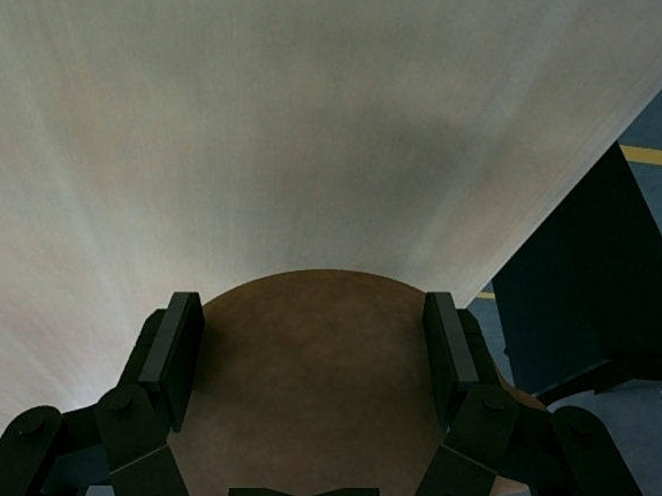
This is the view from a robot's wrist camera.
### Farther one, the spot at column 556, row 99 or the spot at column 541, row 178?
The spot at column 541, row 178 lies farther out.

### What's the camera depth reading for the spot at column 403, row 99?
Estimated at 19.3 centimetres.

### Could you estimate how far the spot at column 107, row 269 is from the camera?
Roughly 29.8 centimetres from the viewpoint.

### How far away from the viewer does the spot at column 2, row 159 sit?
The spot at column 2, row 159 sits about 21.7 centimetres away.

### Which of the spot at column 520, row 195 and the spot at column 119, row 52 is the camera farther from?
My answer is the spot at column 520, row 195.

### Please determine how far apart the spot at column 556, row 99 and the spot at column 107, row 269 are.
Looks like 26.2 centimetres.

